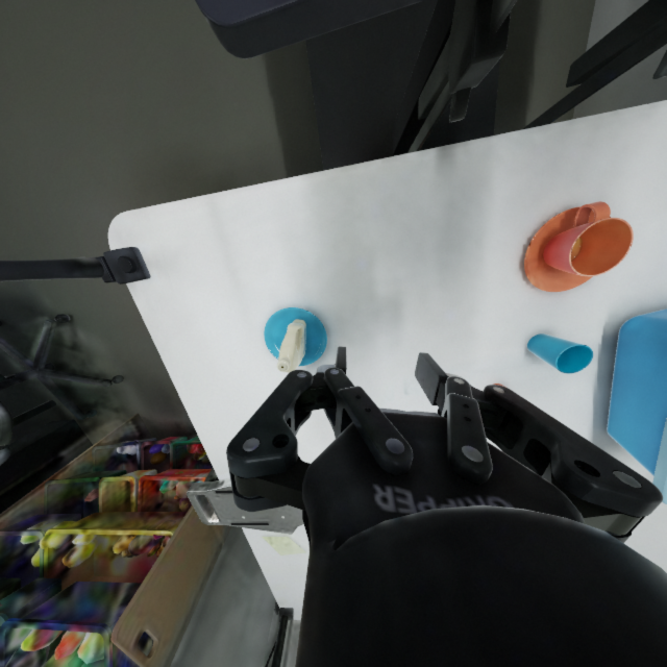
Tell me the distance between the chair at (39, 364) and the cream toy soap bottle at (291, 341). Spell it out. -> one hundred eighty-seven centimetres
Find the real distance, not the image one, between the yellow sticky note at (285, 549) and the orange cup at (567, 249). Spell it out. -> eighty-three centimetres
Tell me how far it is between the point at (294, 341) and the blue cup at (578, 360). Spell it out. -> thirty-seven centimetres
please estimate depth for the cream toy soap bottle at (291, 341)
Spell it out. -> twenty-six centimetres
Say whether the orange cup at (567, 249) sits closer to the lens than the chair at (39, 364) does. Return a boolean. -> true
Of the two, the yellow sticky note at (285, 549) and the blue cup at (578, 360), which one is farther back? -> the yellow sticky note
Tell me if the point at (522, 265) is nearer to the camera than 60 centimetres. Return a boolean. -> true
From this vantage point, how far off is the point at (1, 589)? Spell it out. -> sixty-eight centimetres
